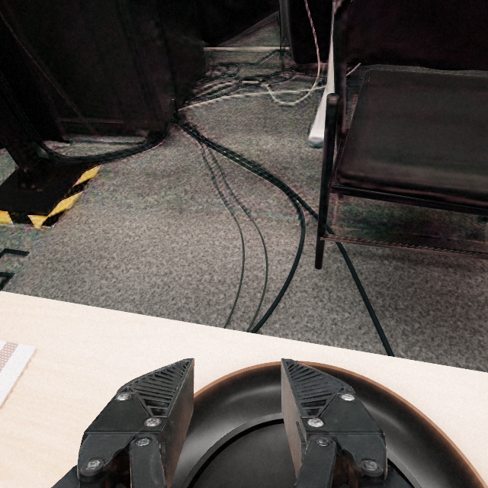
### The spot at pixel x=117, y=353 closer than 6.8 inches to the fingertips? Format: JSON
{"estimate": true}

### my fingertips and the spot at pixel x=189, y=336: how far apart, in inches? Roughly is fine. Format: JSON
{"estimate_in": 4}

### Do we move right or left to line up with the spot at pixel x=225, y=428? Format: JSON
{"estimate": "left"}

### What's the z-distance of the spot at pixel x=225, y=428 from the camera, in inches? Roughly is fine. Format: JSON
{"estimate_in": 8}

